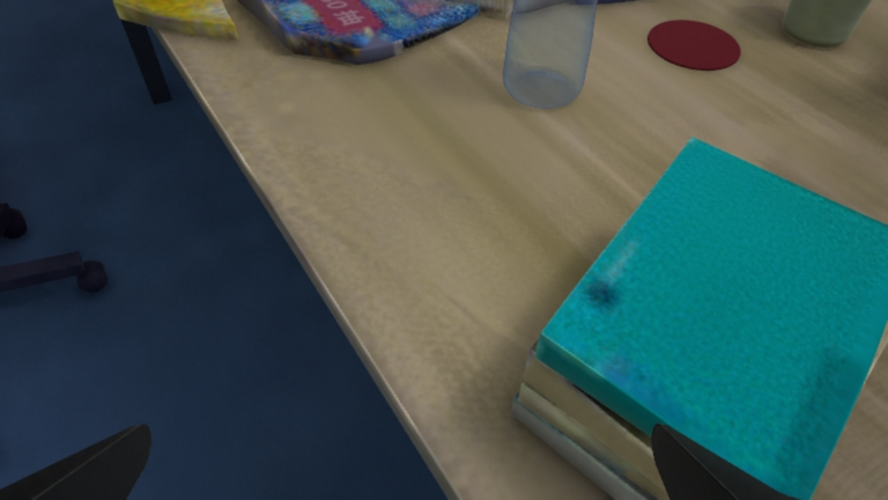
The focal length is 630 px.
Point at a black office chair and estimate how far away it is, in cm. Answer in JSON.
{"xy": [94, 280], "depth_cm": 128.2}
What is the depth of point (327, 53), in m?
0.60
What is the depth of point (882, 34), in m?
0.67
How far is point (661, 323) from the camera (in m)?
0.31
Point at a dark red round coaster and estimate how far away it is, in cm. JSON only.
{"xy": [702, 51], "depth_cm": 62.9}
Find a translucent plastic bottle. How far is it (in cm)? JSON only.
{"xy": [557, 73], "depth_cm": 53.2}
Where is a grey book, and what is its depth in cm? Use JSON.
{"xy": [607, 478], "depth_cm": 33.3}
